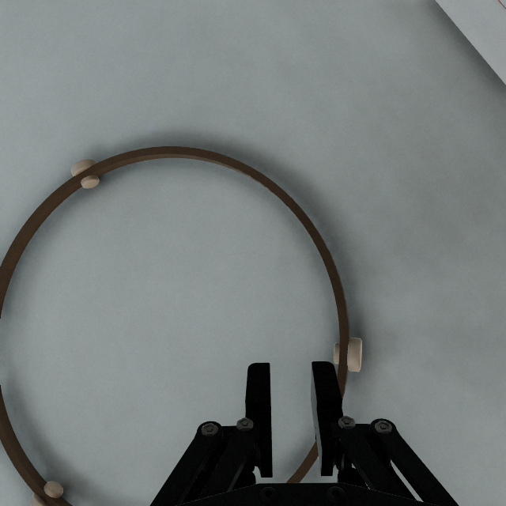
Say the move that gets the fingers lined up with the roller ring at <84, 176>. No need to be exact. Don't use digits. left: ten centimetres and up: four centimetres
Along the approach axis only, how far from the fingertips to the roller ring at <84, 176>? No need to be exact. Don't use digits. ten centimetres
Give the straight-line distance between point <334, 80> and the tool tip. No need to be exact. Don't use digits. fourteen centimetres
Must the end effector translate rightward to align with point <380, 52>? Reply YES or NO. YES
